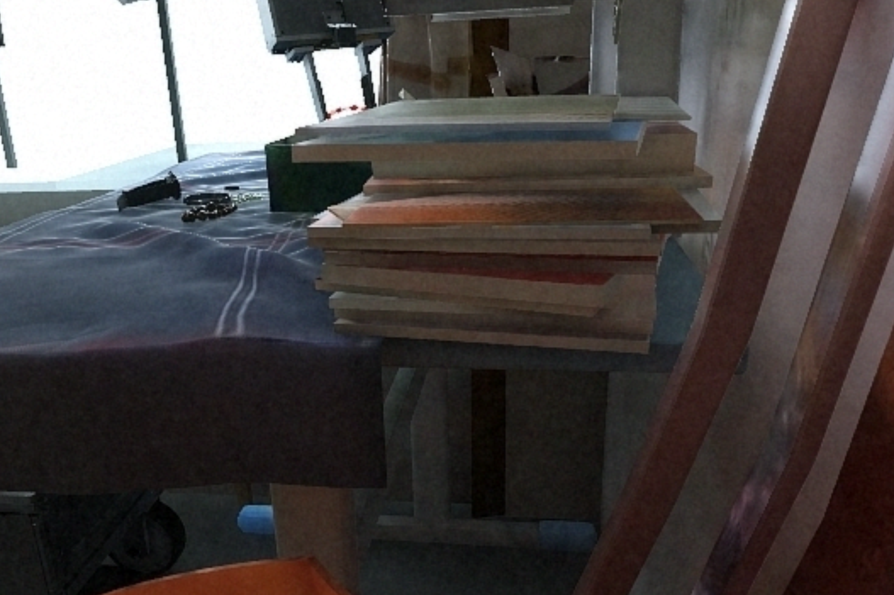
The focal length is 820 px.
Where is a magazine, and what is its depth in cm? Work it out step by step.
Position in the image: (448, 319)
Edges: (334, 313), (653, 327)
Size in the image = sqrt((653 - 334)^2 + (327 - 313)^2) = 319 px
Physical size ≈ 19.5 cm
Depth = focal length * physical size / size in the image = 820 * 19.5 / 319 = 50.1 cm
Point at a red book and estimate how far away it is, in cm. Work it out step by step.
Position in the image: (463, 261)
Edges: (324, 259), (659, 265)
Size in the image = sqrt((659 - 324)^2 + (265 - 259)^2) = 335 px
Physical size ≈ 20.1 cm
Depth = focal length * physical size / size in the image = 820 * 20.1 / 335 = 49.2 cm
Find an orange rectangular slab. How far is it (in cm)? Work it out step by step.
Position in the image: (548, 212)
Edges: (330, 212), (692, 205)
Size in the image = sqrt((692 - 330)^2 + (212 - 205)^2) = 362 px
Physical size ≈ 21.8 cm
Depth = focal length * physical size / size in the image = 820 * 21.8 / 362 = 49.4 cm
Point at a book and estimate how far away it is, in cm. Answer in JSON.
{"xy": [570, 287], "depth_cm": 45.5}
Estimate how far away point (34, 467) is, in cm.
54.5
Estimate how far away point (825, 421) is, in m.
0.294
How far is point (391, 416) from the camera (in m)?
1.050
